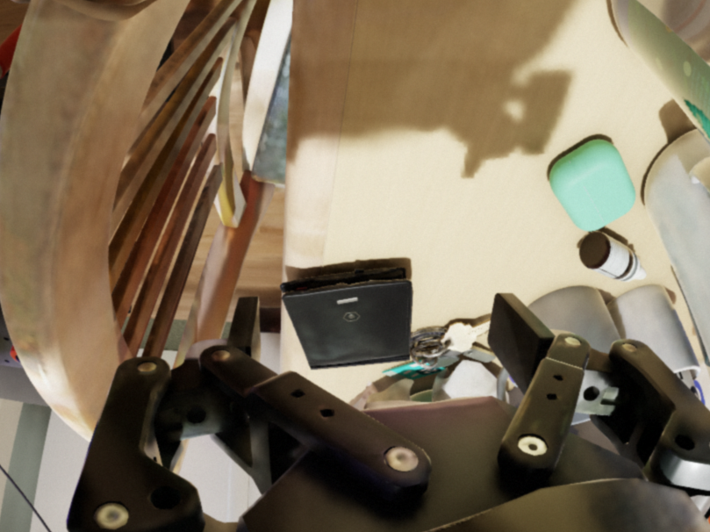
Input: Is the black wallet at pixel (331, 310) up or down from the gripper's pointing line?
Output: down
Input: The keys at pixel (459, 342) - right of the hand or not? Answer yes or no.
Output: Yes.
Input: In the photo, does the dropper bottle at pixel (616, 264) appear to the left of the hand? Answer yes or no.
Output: No.
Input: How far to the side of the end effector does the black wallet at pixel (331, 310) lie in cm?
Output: left: 0.6
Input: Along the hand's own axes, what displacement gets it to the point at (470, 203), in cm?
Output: right: 7.2, up: 2.0, forward: 9.0
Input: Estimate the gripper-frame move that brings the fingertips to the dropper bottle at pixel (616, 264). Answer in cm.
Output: right: 18.2, down: 1.4, forward: 7.9
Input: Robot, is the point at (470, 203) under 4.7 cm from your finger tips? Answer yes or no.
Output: No.
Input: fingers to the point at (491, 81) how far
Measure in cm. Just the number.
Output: 11.7
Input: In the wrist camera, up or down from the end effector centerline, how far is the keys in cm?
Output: down: 10.7
